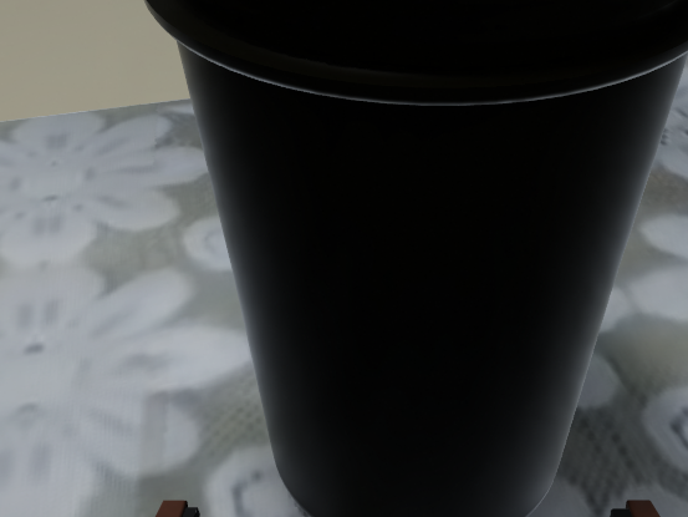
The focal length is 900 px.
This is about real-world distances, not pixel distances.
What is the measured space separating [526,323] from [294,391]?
0.046m

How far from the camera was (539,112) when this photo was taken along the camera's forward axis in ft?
0.369

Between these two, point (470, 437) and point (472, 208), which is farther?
point (470, 437)

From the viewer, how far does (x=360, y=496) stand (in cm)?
17.3

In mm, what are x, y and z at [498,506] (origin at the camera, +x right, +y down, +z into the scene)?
(31, 49, 177)

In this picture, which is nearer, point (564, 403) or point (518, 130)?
point (518, 130)

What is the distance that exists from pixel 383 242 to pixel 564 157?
0.027 m

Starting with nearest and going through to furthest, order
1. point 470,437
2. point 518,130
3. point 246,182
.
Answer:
point 518,130 < point 246,182 < point 470,437

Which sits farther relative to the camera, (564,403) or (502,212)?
(564,403)

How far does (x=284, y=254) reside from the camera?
0.138 metres

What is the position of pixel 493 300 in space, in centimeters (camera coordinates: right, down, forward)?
(2.3, 0.6, 13.5)

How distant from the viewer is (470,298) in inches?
5.25

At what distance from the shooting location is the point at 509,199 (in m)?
0.121

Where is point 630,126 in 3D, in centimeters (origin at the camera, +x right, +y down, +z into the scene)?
(4.0, -1.8, 12.3)

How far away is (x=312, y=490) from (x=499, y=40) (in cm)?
10.9

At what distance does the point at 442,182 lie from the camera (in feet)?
0.388

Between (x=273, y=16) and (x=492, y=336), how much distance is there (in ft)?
0.198

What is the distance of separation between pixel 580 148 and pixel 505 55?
0.065 ft

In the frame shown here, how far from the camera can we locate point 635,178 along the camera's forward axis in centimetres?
13.5

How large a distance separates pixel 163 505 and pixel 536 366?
69 millimetres

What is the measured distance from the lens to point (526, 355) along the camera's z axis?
0.481ft

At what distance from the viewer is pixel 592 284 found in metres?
0.145

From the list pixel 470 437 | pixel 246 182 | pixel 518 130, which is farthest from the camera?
pixel 470 437
